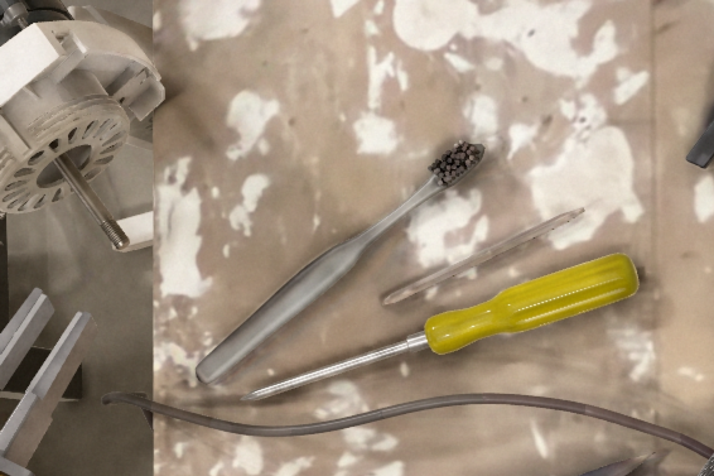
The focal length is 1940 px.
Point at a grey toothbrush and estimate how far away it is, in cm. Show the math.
Location: (222, 359)
Edges: (196, 376), (479, 143)
Size in the image = sqrt((479 - 196)**2 + (376 - 143)**2) = 367 px
True size ~ 19.9 cm
Depth = focal length * true size / size in the image = 1940 * 19.9 / 367 = 105.2 cm
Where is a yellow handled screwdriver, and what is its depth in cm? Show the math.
Location: (573, 289)
Edges: (246, 400), (636, 270)
Size in the image = sqrt((636 - 246)**2 + (400 - 270)**2) = 411 px
True size ~ 21.9 cm
Depth = focal length * true size / size in the image = 1940 * 21.9 / 411 = 103.4 cm
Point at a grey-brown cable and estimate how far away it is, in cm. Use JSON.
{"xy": [486, 398], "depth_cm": 96.0}
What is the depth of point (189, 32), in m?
1.065
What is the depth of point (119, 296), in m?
1.955
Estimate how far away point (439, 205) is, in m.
1.025
